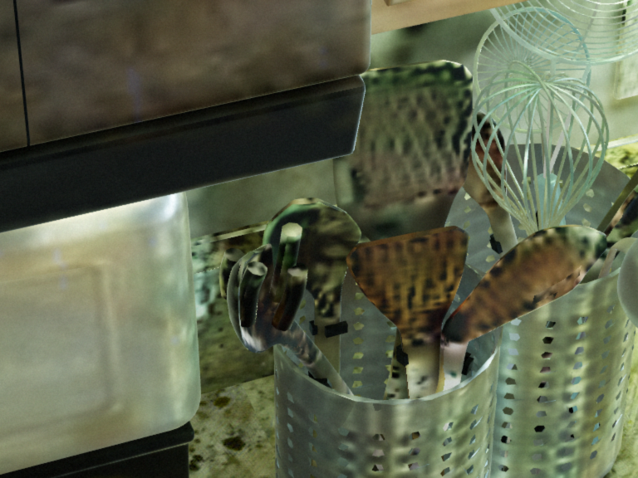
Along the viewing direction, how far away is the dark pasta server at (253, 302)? 1.13 m
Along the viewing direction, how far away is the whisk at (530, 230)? 1.30 m
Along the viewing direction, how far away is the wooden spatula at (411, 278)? 1.25 m
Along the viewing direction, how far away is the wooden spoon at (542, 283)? 1.25 m
